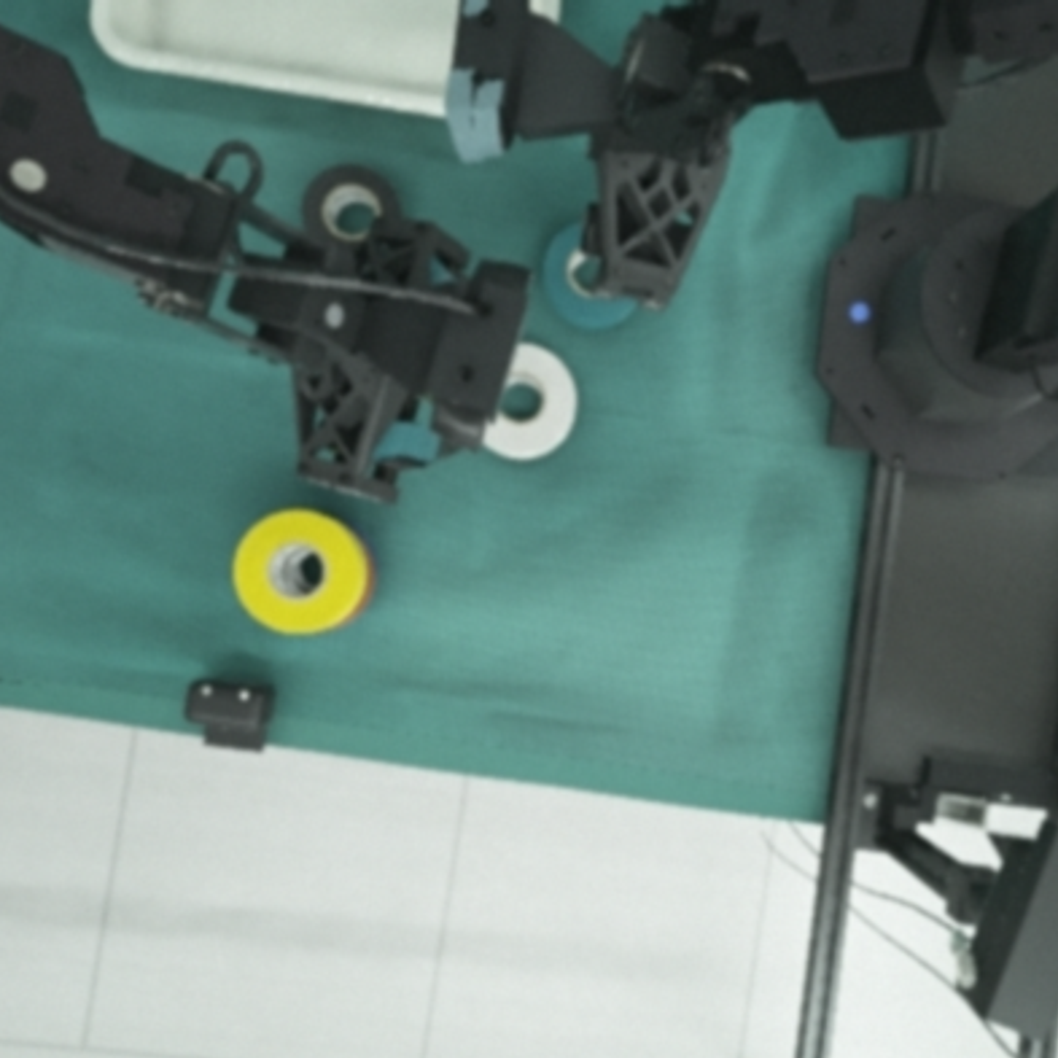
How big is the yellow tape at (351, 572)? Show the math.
Real size: about 7.9 cm
Edge pixels: (234, 572), (365, 572)
Size in the image = 365 - 234 = 131 px
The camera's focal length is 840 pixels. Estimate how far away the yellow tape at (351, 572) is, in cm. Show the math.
Depth = focal length * real size / size in the image = 840 * 7.9 / 131 = 50.7 cm
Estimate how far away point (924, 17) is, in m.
0.297
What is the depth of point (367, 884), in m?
1.306
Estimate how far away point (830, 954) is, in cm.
61.0
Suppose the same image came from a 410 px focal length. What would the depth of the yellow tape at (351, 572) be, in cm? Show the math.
Depth = focal length * real size / size in the image = 410 * 7.9 / 131 = 24.7 cm
